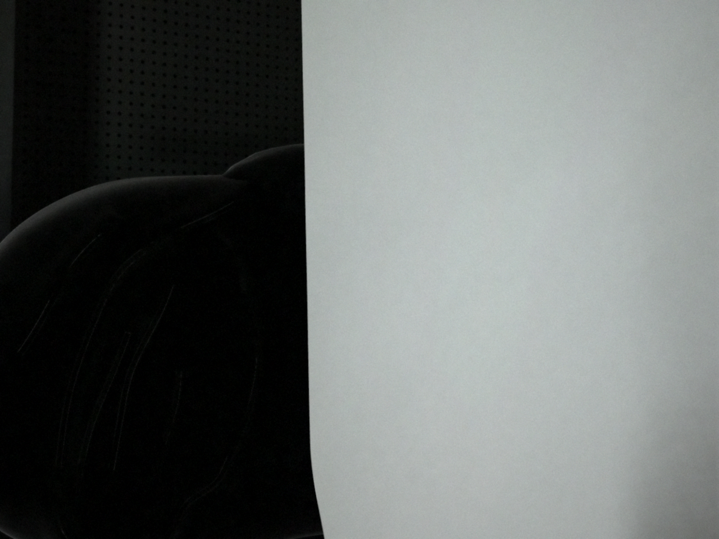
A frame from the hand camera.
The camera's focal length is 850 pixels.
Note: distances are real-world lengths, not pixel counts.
**Question:** How far apart, point to point, are the spot at <331, 215> and the spot at <533, 30>?
**Answer:** Approximately 20.7 centimeters.

**Question:** Which of these is closer to the viewer: the spot at <557, 482> or the spot at <0, 338>?
**Answer:** It looks like the spot at <557, 482> is nearer.

**Question:** Please report the distance between the lens and the spot at <533, 30>.
**Answer:** Looks like 32.2 centimeters.

**Question:** What's the camera's distance to the spot at <487, 165>?
**Answer:** Maybe 35.0 centimeters.

